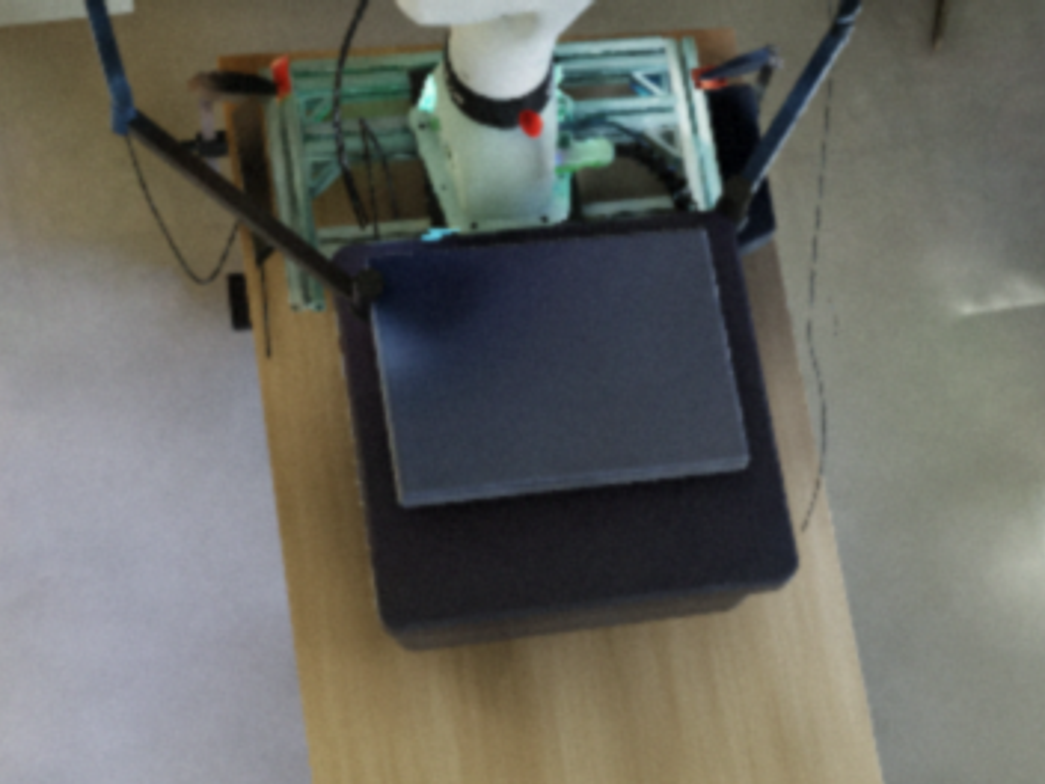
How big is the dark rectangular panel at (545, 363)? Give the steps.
True span ≈ 36.0 cm
Opposite edges: (380, 382), (726, 344)
Span in pixels = √((726 - 380)² + (382 - 344)²) = 348 px
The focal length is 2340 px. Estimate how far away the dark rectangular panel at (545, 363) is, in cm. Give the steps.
Depth = focal length × true span / span in pixels = 2340 × 36.0 / 348 = 242.1 cm
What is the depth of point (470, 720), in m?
2.484
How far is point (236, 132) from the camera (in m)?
2.584
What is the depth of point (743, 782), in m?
2.507
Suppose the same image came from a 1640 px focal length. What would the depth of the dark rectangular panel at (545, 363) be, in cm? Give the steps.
Depth = focal length × true span / span in pixels = 1640 × 36.0 / 348 = 169.7 cm
